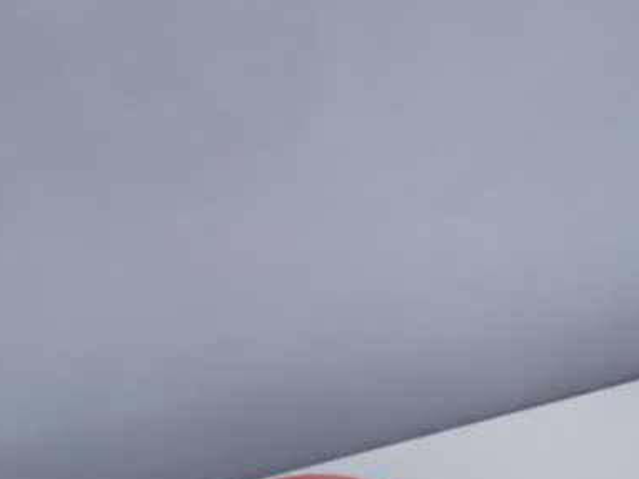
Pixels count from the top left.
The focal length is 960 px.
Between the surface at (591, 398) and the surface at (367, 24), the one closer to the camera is the surface at (367, 24).
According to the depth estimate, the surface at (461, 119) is 27 centimetres from the camera.
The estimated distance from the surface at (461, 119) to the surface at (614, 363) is 15 centimetres.
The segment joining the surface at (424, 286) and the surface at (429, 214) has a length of 3 centimetres.
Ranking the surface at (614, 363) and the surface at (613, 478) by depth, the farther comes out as the surface at (614, 363).
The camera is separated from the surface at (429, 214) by 29 centimetres.
